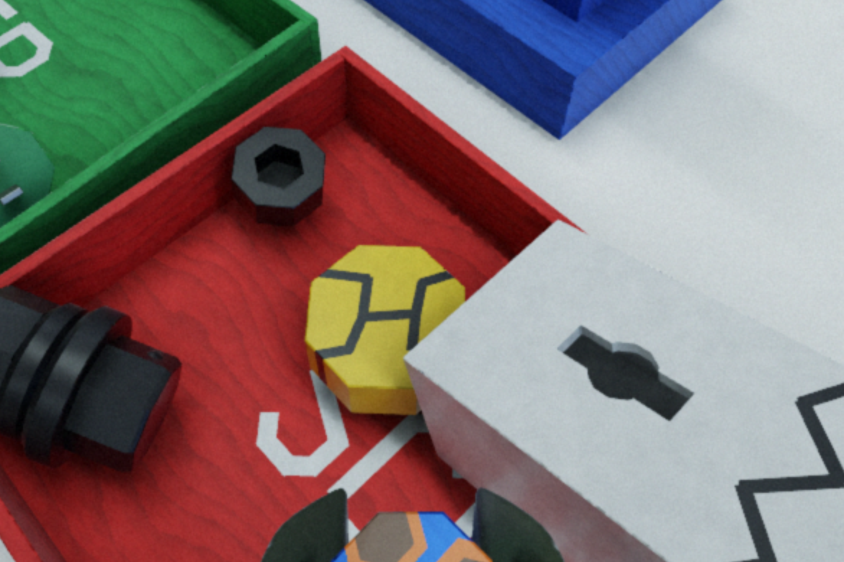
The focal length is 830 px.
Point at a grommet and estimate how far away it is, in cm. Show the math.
Location: (287, 167)
Edge pixels: (273, 224), (281, 128)
Size in pixels = √((281 - 273)² + (224 - 128)²) = 96 px
Actual size ≈ 2.7 cm
Distance = focal length × actual size / size in pixels = 830 × 2.7 / 96 = 23.3 cm
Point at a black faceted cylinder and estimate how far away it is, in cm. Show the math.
Location: (105, 395)
Edge pixels: (26, 456), (86, 310)
Size in pixels = √((86 - 26)² + (456 - 310)²) = 158 px
Actual size ≈ 3.4 cm
Distance = focal length × actual size / size in pixels = 830 × 3.4 / 158 = 17.9 cm
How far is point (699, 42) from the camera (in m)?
0.294
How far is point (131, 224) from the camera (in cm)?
22.2
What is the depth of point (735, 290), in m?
0.238
